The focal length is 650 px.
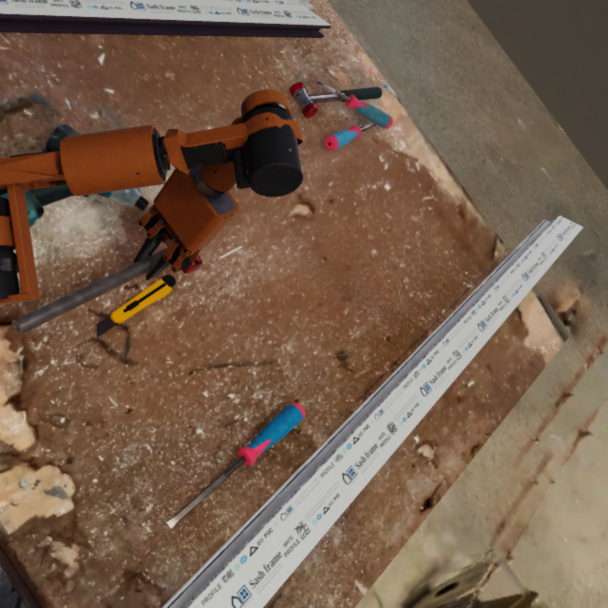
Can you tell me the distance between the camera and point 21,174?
639 mm

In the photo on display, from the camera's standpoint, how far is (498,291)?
1.427m

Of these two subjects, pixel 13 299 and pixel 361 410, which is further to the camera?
pixel 361 410

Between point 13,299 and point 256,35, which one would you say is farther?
point 256,35

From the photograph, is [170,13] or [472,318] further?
[472,318]

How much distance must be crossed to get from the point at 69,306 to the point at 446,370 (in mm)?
699

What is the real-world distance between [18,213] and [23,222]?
0.47 inches

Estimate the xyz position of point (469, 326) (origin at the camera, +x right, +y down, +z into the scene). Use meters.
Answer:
(0.335, 0.045, 1.317)

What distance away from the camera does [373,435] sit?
3.457 ft

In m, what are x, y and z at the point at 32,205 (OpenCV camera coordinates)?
(-0.370, -0.134, 0.890)

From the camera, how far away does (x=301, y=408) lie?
3.279ft

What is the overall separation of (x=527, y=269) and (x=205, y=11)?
2.977 ft

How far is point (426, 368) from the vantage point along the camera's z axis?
119.2 centimetres

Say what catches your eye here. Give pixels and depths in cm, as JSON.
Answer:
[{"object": "white window frame profile", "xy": [237, 570], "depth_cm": 83.3}, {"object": "red faced mallet", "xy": [79, 299], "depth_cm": 82.5}, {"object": "yellow utility knife", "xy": [132, 306], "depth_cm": 94.0}]

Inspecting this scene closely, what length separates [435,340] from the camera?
129.0cm

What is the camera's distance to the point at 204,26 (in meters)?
1.309

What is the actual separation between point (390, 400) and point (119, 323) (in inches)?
18.42

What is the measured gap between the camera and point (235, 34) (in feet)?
4.480
